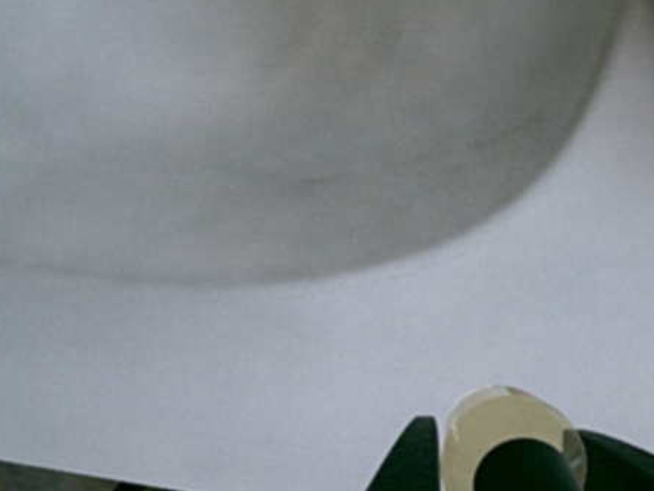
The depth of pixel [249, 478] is 0.21 m.
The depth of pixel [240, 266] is 0.22 m.
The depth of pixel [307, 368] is 0.21 m.
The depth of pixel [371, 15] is 0.30 m.
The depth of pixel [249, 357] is 0.21 m.
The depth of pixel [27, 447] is 0.22 m.
